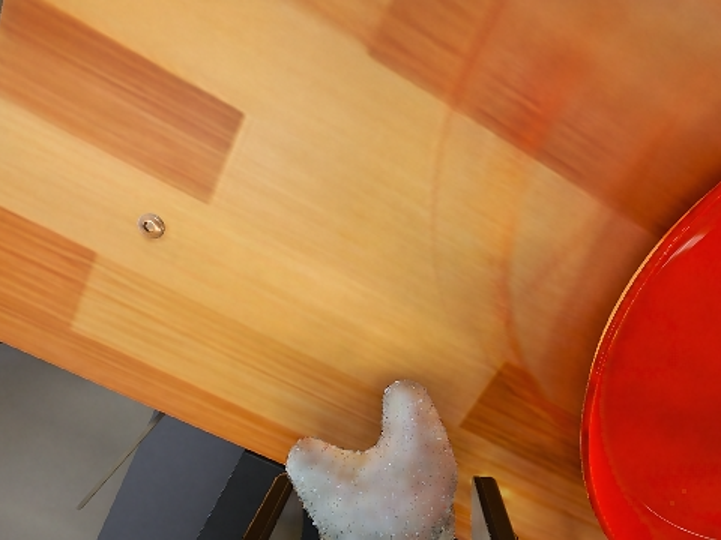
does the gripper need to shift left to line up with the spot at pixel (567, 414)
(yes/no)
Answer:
No
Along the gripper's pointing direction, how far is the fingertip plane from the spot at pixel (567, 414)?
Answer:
Approximately 1.1 centimeters
